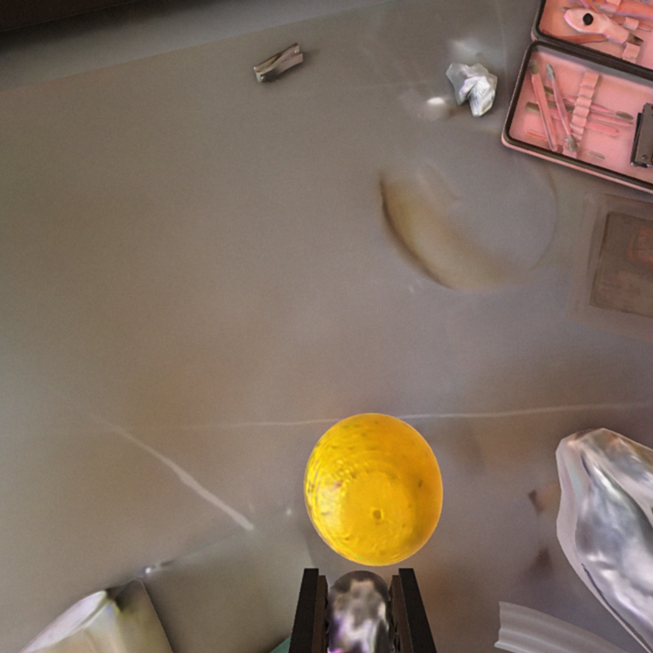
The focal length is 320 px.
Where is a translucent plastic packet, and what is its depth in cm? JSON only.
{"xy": [652, 244], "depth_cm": 27.4}
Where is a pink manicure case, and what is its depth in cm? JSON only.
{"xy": [621, 88], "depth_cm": 29.1}
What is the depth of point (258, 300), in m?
0.266
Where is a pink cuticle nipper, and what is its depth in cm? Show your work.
Position in the image: (592, 14)
Endpoints: (592, 42), (593, 3)
Size in the image = √((593 − 592)² + (42 − 3)²) = 39 px
Physical size ≈ 3.4 cm
Depth = focal length × physical size / size in the image = 320 × 3.4 / 39 = 27.9 cm
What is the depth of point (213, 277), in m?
0.266
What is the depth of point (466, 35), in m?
0.294
